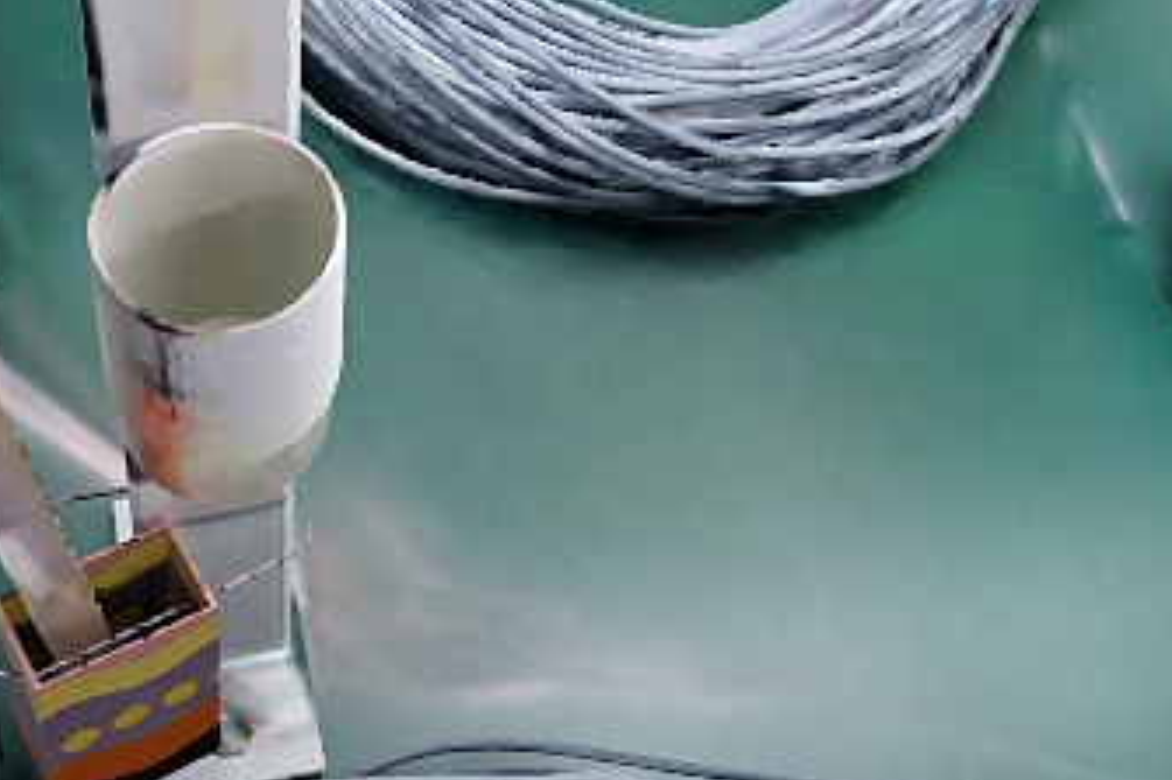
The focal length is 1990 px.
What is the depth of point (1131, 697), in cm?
86.7
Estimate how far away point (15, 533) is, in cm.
69.1
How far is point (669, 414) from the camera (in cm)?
93.9
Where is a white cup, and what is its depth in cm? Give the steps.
Position in the image: (215, 323)
Opposite edges: (216, 122), (216, 506)
Apparent span = 506 - 122 = 384 px
Physical span ≈ 11.6 cm
Depth = focal length * physical span / apparent span = 1990 * 11.6 / 384 = 60.1 cm
